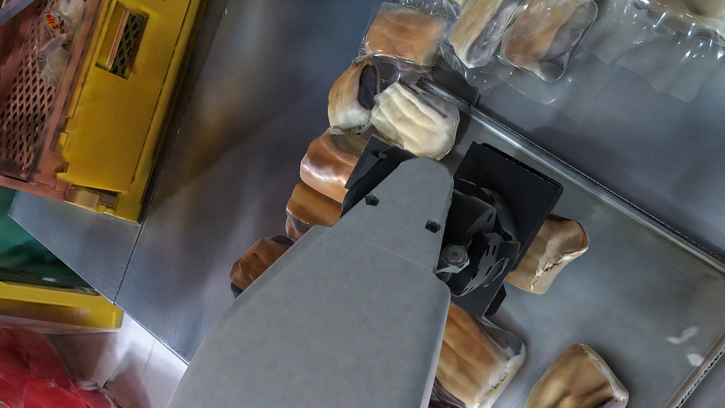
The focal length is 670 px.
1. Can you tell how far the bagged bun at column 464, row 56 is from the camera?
It's about 69.2 cm away.
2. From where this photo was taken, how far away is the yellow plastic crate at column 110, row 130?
I'd estimate 109.8 cm.
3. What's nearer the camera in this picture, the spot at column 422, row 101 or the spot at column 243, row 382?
The spot at column 243, row 382 is in front.
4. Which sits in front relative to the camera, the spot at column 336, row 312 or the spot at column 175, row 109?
The closer one is the spot at column 336, row 312.
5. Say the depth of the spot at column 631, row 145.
About 59.7 cm.
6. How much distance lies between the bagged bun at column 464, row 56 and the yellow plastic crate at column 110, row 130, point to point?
Roughly 65.8 cm.
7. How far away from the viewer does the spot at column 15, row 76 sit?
Roughly 140.7 cm from the viewpoint.
